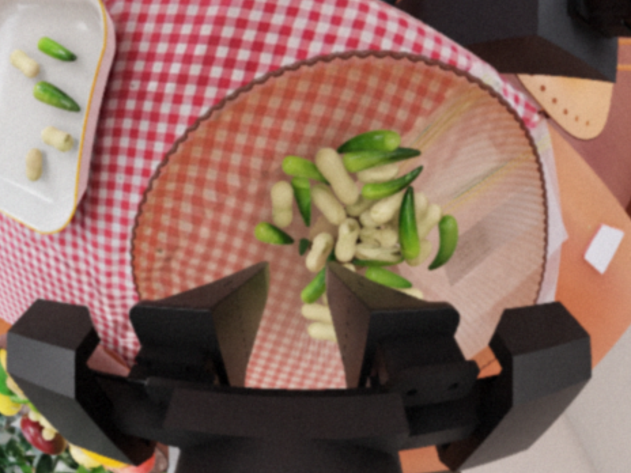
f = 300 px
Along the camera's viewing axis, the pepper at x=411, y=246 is 213mm out.
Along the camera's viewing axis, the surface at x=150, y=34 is 162mm out.
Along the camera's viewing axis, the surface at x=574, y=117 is 485mm out.
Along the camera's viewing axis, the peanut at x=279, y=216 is 210mm out.
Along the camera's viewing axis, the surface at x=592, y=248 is 274mm out.
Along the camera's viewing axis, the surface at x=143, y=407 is 71mm out.
